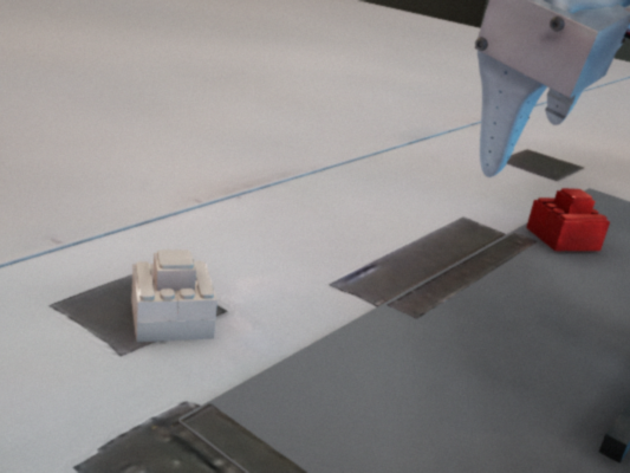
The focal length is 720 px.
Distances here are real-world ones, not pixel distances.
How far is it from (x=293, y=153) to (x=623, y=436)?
329mm

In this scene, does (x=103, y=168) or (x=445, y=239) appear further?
(x=103, y=168)

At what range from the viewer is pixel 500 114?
1.022 ft

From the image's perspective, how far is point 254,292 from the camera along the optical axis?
342mm

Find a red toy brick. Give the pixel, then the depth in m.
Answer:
[573, 221], 0.418 m

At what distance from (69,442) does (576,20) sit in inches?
9.00

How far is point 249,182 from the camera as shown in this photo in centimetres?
46.8

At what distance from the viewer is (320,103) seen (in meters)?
0.674

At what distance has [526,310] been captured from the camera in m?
0.355

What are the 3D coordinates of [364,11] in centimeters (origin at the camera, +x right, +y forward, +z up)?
(9.0, 130.8, 40.8)

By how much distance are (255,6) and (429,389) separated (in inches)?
39.92

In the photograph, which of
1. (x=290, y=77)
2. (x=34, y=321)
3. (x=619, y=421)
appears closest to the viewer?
(x=619, y=421)

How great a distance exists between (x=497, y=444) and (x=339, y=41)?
801 mm

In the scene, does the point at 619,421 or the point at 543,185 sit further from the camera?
the point at 543,185

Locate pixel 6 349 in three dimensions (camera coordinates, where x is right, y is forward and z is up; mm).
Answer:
(-119, 276, -44)

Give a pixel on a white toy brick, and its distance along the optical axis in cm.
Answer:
[168,290], 29.1 cm

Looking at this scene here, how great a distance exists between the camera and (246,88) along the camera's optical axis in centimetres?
69.0

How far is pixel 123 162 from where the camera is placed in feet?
1.544

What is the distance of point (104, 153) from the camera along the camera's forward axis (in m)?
0.482
